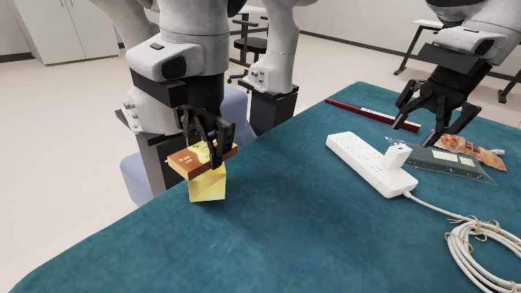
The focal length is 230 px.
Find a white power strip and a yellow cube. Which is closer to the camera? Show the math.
White power strip: pixel (362, 151), depth: about 59.3 cm
Yellow cube: pixel (215, 182), depth: about 42.8 cm
Comparison: 42.8 < 59.3
Answer: yellow cube
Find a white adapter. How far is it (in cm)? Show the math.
Position in the image: (393, 155)
Edge pixels: (387, 169), (403, 144)
Apparent size = sqrt((403 - 387)^2 + (169 - 144)^2) = 30 px
Actual size: about 7.2 cm
Depth = focal length * actual size / apparent size = 230 * 7.2 / 30 = 55.2 cm
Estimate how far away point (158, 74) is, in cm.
25.3
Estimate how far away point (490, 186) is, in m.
0.573
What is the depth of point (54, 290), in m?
0.312
